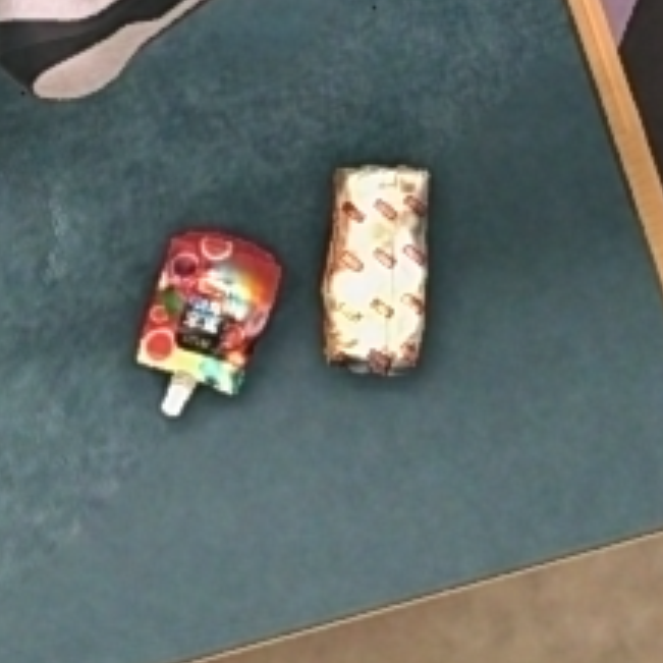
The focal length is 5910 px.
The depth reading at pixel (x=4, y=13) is 4.19 m.
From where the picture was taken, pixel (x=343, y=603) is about 4.42 m away.
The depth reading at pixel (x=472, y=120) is 4.54 m.
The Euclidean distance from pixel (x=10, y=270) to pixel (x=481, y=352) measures 0.36 m.
